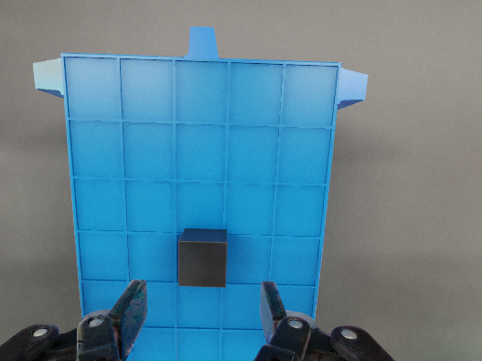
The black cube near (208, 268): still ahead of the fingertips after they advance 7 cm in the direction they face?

No.

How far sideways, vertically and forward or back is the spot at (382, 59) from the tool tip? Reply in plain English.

Should be 20.5 cm to the right, 19.4 cm up and 22.7 cm forward.

